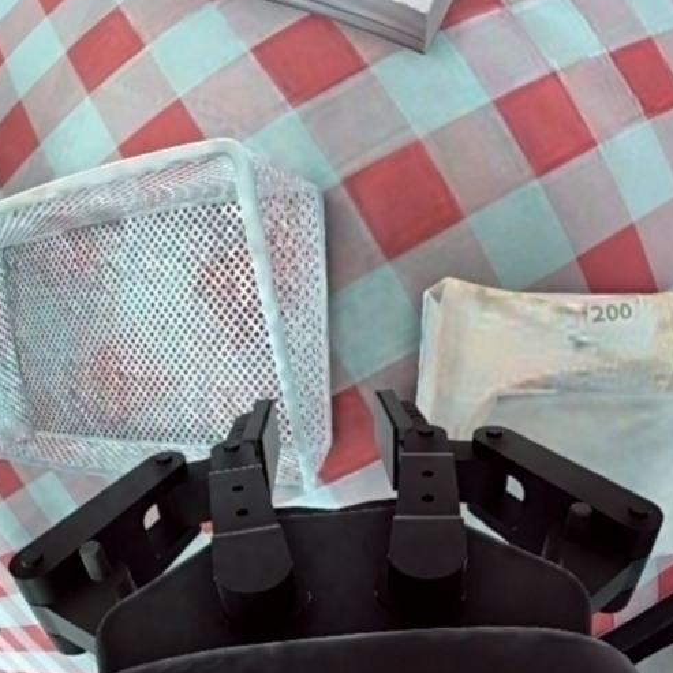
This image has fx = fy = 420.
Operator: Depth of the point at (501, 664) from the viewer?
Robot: 2.2cm
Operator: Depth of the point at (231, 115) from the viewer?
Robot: 17.1cm
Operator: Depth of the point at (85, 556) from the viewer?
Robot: 6.4cm
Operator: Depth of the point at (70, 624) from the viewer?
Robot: 5.3cm
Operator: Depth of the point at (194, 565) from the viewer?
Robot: 6.5cm
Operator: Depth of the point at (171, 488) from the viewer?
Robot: 9.7cm
